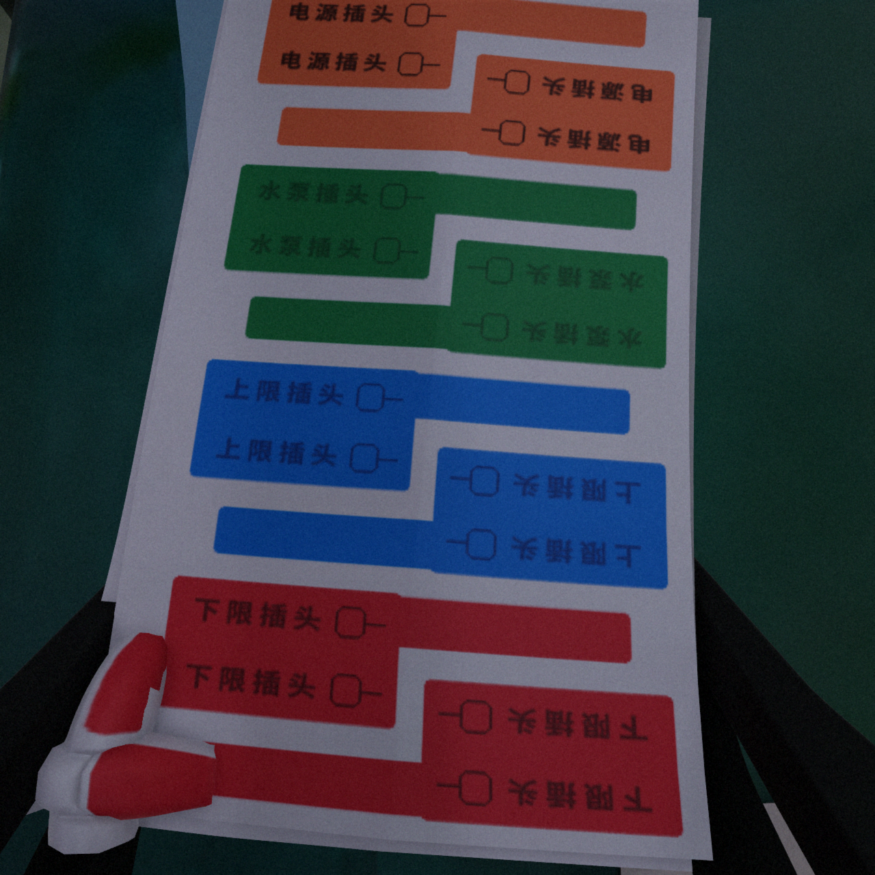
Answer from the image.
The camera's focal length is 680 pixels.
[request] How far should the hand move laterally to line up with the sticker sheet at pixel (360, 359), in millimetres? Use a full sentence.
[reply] In the left-right direction, the sticker sheet at pixel (360, 359) is displaced from the claw by 8mm left.
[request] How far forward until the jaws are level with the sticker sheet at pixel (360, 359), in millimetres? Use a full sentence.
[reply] The remaining forward travel before the fingers are even with the sticker sheet at pixel (360, 359) is 14mm.
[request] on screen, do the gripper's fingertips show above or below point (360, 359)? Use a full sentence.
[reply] The gripper's fingertips appear below point (360, 359) in the shot.
